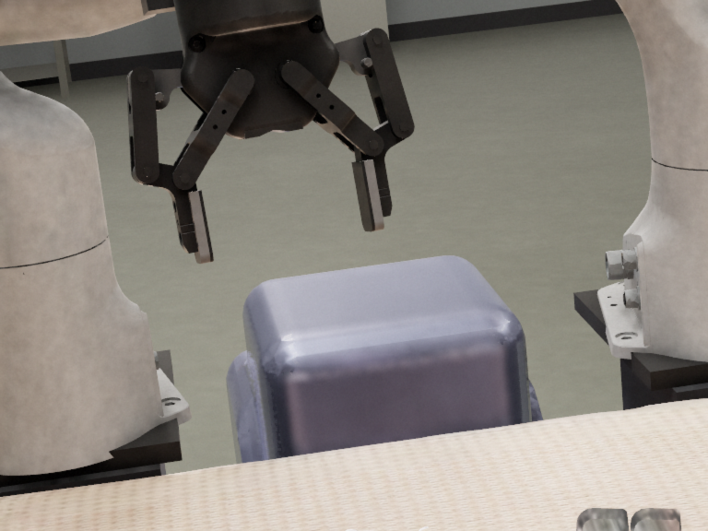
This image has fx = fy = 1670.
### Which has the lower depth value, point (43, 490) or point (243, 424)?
point (43, 490)

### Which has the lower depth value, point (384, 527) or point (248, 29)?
point (248, 29)

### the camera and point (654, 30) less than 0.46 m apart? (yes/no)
No

